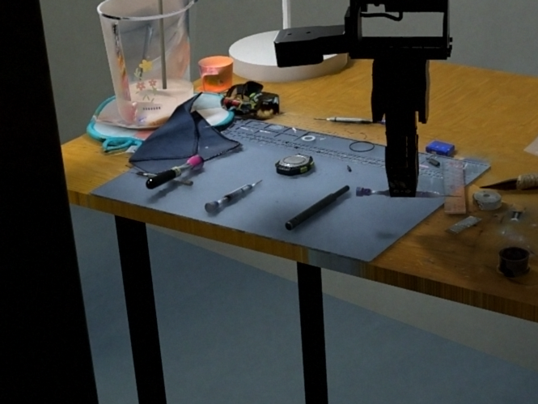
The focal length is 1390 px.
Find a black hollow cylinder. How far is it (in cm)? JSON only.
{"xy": [514, 263], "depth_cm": 137.3}
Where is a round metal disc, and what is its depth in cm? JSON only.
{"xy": [485, 196], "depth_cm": 153.7}
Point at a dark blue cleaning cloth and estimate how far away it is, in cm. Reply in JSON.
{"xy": [180, 125], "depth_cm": 174.4}
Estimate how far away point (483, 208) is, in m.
1.53
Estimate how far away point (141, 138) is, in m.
1.75
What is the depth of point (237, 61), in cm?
196.7
